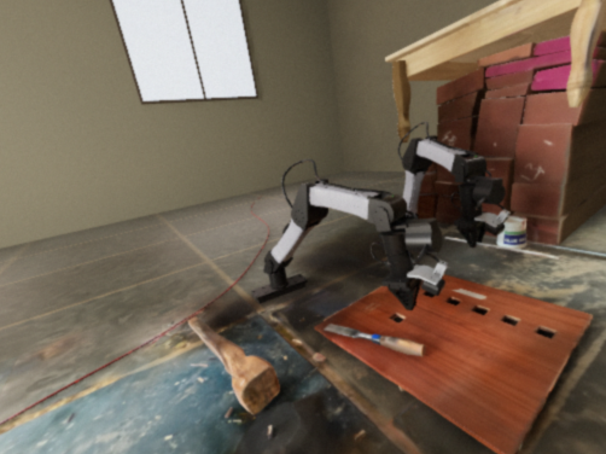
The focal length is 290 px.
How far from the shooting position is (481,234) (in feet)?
2.98

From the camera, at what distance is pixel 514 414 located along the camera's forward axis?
460mm

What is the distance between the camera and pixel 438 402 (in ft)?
1.67

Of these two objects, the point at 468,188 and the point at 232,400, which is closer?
the point at 232,400

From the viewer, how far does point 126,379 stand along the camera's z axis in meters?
0.76

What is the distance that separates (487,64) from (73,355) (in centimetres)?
175.3

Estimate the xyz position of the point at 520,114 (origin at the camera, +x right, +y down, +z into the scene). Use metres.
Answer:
(0.830, -0.422, 1.094)

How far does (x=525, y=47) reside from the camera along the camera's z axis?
3.400ft

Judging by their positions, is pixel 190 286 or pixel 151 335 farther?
pixel 190 286

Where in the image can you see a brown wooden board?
(467,351)

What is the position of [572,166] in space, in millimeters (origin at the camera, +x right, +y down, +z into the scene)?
(992, -218, 1034)

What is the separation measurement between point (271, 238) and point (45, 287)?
3.690 feet

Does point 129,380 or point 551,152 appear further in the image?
point 551,152

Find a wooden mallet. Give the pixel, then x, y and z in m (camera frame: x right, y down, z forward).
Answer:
(258, 386), at (-0.087, 0.329, 0.587)

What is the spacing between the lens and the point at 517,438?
42.3cm

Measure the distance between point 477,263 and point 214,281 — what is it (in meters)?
1.04

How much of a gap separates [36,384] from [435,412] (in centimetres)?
99.0

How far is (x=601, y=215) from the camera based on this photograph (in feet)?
4.21

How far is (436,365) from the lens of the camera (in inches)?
23.28
